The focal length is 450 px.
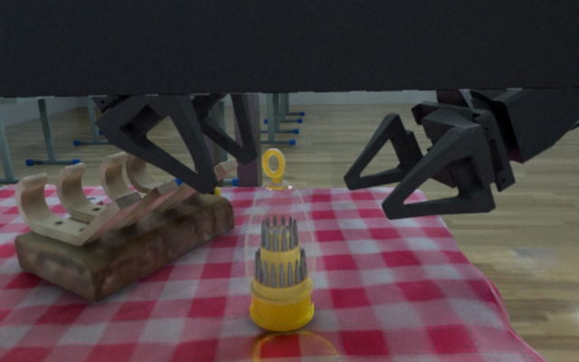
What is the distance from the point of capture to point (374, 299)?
1.268 ft

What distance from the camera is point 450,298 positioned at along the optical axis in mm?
376

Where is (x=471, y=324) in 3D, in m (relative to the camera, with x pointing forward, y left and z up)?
(0.345, -0.140, -0.110)

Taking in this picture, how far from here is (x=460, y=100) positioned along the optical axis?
360 mm

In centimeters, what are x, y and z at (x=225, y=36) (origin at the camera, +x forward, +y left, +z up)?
(13.4, 1.9, 4.3)

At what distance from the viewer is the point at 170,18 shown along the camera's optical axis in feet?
0.440

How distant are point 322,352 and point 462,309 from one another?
0.124 m

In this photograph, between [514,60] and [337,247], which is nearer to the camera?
[514,60]

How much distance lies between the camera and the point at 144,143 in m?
0.315

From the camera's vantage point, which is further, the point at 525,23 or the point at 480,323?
the point at 480,323

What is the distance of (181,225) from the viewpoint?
46.6cm

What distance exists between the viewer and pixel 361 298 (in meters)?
0.389

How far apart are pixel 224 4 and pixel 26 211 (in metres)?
0.402

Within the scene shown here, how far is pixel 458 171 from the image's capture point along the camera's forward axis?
33.0 centimetres

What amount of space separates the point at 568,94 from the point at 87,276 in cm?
42.2

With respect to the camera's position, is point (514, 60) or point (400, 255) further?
point (400, 255)

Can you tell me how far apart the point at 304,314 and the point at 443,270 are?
15.6cm

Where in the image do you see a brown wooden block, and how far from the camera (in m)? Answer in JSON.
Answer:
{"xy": [120, 232], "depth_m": 0.441}
